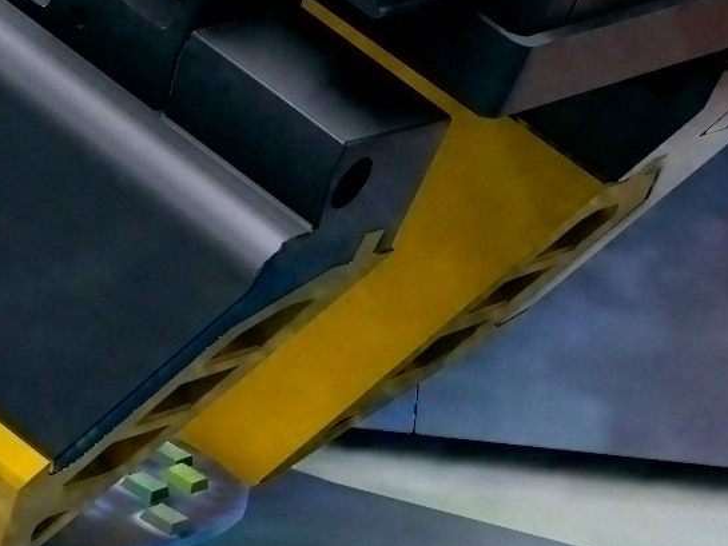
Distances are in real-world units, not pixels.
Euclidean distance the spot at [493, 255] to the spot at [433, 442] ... 101mm
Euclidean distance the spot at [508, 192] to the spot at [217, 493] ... 48mm
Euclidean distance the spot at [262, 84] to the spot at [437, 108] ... 21mm
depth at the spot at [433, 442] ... 673mm
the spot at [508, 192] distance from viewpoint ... 572mm
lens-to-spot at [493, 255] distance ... 575mm
